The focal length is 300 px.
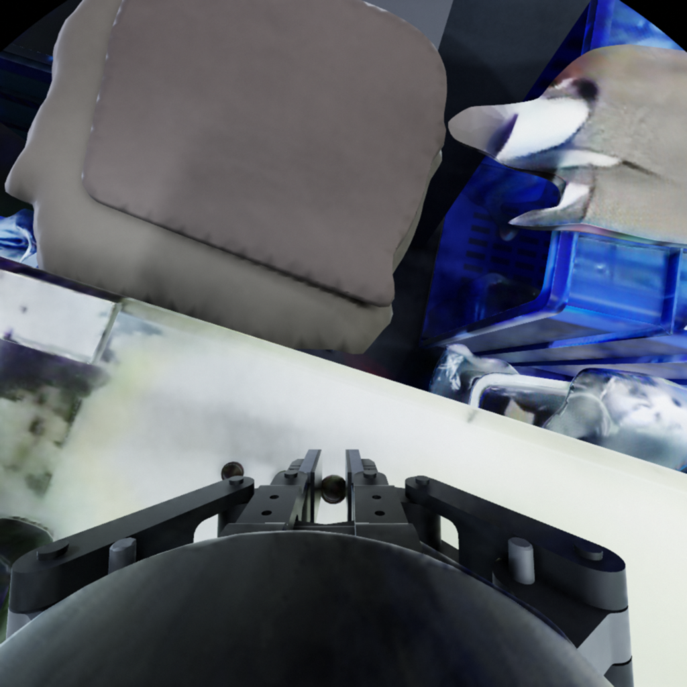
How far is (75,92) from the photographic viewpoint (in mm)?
336

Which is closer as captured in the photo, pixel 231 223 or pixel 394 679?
pixel 394 679

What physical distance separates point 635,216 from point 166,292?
21.34 inches

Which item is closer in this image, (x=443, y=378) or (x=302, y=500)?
(x=302, y=500)

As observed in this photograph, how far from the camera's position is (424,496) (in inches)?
3.80

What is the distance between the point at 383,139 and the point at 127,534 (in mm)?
372

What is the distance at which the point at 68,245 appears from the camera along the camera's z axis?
0.325 m

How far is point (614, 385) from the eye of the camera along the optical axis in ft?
1.866

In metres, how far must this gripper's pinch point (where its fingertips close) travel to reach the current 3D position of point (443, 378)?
0.570

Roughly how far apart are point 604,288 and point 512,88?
310 mm

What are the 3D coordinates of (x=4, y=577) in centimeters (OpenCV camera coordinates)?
(-17.8, 12.3, 15.9)

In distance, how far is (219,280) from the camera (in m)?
0.320

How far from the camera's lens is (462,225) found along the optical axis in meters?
0.974

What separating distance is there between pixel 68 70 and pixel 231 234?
0.277 m

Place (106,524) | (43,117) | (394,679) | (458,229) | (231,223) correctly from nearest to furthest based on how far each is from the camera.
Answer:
1. (394,679)
2. (106,524)
3. (231,223)
4. (43,117)
5. (458,229)

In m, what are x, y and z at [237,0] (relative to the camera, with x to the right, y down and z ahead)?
(-0.118, -0.383, 0.338)

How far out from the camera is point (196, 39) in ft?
1.090

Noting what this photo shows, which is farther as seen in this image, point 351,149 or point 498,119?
point 498,119

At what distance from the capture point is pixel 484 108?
1.189 ft

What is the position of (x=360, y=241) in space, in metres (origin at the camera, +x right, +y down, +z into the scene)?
(0.017, -0.102, 0.301)

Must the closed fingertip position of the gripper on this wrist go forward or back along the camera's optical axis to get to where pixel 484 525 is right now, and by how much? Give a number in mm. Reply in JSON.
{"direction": "back", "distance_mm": 68}

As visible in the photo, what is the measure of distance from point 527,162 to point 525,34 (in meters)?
0.156

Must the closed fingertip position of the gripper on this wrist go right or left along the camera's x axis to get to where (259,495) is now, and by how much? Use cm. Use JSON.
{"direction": "left", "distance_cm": 1.8}

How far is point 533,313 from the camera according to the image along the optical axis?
0.387 m

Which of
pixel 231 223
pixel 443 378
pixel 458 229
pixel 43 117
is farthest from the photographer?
pixel 458 229

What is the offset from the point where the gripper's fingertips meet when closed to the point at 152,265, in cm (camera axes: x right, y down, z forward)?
(-19.9, -14.7, 17.7)

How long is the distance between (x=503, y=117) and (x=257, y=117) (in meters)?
0.287
